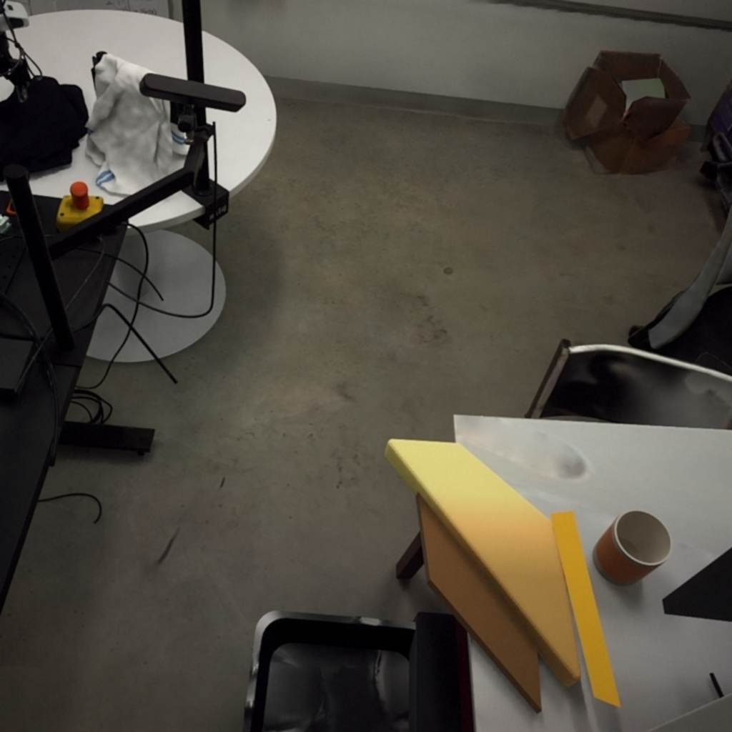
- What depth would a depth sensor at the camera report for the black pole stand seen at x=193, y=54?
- about 1.5 m
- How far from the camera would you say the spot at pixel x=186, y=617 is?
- about 1.9 m
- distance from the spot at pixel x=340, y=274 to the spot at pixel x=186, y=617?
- about 1.3 m
